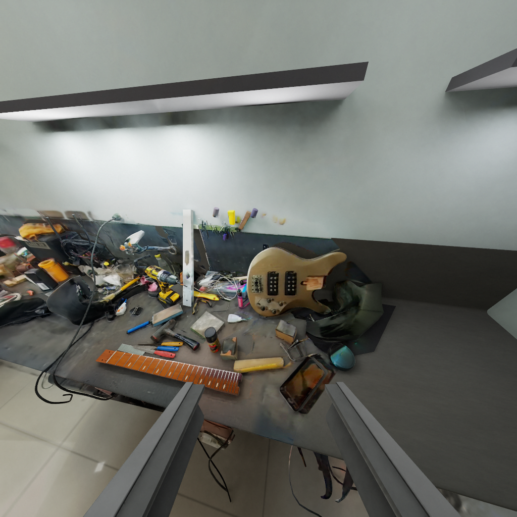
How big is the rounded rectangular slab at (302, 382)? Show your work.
Actual span ≈ 16.0 cm
Edge pixels: (286, 401), (318, 365)
Span in the image = √((318 - 286)² + (401 - 365)²) = 48 px
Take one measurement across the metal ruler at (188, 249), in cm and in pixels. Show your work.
Actual span ≈ 47.4 cm
Edge pixels: (188, 209), (188, 305)
Span in the image = 305 - 209 = 96 px
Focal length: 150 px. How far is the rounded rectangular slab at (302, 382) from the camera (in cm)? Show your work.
Depth = focal length × actual span / span in the image = 150 × 16.0 / 48 = 50.0 cm
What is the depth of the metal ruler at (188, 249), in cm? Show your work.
Depth = focal length × actual span / span in the image = 150 × 47.4 / 96 = 74.1 cm
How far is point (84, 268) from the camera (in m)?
0.985
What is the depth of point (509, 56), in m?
0.278
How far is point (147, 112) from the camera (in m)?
0.535
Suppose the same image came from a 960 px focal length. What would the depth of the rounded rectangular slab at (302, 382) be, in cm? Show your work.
Depth = focal length × actual span / span in the image = 960 × 16.0 / 48 = 320.0 cm
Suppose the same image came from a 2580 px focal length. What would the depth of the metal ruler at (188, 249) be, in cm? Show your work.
Depth = focal length × actual span / span in the image = 2580 × 47.4 / 96 = 1273.9 cm
